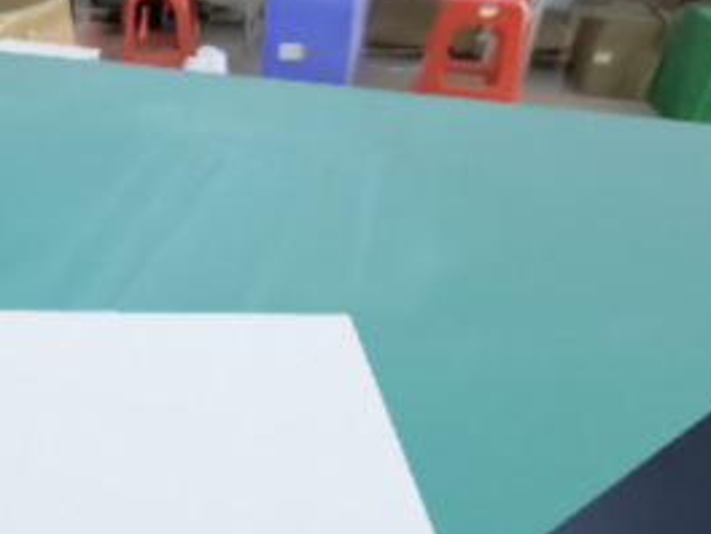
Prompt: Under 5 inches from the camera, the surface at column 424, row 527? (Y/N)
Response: Y

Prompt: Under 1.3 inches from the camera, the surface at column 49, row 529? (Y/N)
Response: N

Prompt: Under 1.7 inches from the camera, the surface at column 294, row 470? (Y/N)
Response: N

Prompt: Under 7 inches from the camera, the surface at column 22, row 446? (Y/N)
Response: Y

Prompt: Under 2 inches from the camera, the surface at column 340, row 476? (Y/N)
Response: N

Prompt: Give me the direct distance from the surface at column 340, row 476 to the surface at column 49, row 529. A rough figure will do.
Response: 4 centimeters

